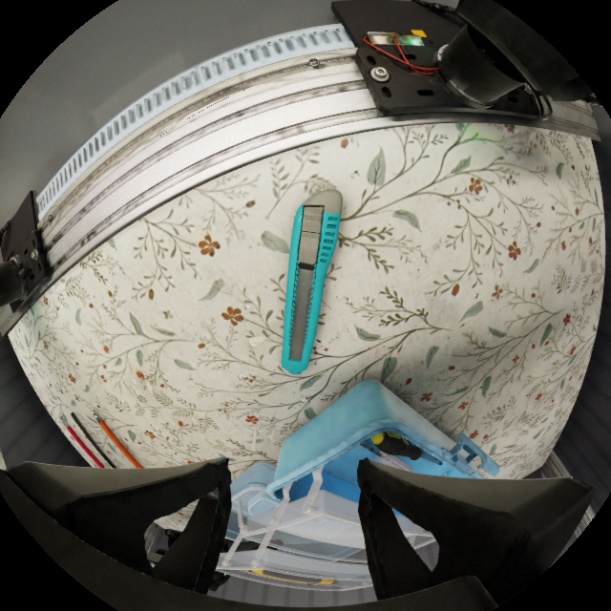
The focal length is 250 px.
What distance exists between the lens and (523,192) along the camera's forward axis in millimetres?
159

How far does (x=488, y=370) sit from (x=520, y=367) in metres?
0.06

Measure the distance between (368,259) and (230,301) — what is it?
4.76 inches

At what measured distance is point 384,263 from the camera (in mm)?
192

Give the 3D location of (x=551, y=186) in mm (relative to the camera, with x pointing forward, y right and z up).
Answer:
(151, 271, 131)

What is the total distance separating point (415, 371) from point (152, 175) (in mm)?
314

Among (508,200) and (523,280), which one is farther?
(523,280)

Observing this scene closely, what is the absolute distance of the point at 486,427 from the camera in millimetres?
255

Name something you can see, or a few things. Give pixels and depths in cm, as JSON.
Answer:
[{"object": "teal utility knife", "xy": [313, 218], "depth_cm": 16.8}, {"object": "orange hex key", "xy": [110, 435], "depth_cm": 27.9}]

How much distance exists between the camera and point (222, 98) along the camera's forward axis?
0.487 feet

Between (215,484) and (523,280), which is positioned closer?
(215,484)

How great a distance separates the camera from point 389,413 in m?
0.17

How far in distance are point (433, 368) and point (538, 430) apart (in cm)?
34.4

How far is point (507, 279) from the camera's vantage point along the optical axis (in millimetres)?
189

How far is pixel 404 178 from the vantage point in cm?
16.9

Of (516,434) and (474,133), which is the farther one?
(516,434)

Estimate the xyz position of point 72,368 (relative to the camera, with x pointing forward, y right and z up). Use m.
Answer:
(0.251, -0.361, -0.098)

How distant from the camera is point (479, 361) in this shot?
0.22 metres
